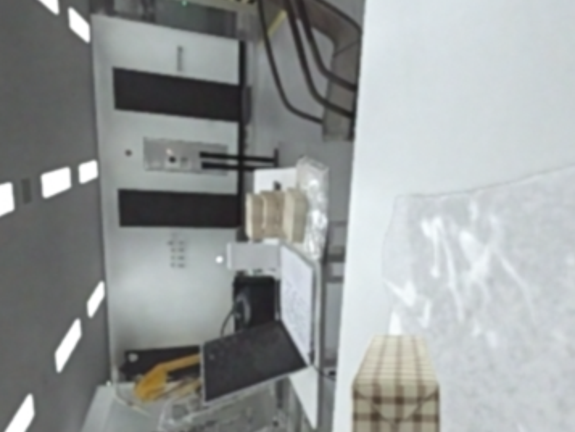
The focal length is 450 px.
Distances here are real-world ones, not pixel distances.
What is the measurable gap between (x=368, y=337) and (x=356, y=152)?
169 millimetres

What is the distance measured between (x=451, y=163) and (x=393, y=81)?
116mm

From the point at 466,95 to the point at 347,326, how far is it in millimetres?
269

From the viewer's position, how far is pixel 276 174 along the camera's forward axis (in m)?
1.560

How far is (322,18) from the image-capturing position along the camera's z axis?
179.3 cm

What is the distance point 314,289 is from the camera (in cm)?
100.8

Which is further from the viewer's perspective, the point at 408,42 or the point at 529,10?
the point at 408,42

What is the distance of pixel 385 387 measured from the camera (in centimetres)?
15.0

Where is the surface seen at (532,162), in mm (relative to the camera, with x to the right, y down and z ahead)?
(105, -24, 178)

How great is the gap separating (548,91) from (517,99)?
0.066 feet

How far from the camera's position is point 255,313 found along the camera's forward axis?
1.525m

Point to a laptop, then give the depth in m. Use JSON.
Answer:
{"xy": [281, 342], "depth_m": 1.189}

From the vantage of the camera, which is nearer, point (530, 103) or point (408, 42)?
point (530, 103)

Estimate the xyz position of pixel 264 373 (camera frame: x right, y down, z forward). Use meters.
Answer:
(-0.043, 0.358, 1.040)

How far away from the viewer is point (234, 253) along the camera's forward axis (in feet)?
4.733

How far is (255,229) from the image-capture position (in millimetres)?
1151

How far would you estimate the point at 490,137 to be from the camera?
21.1 centimetres

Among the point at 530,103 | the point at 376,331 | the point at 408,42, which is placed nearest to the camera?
the point at 530,103
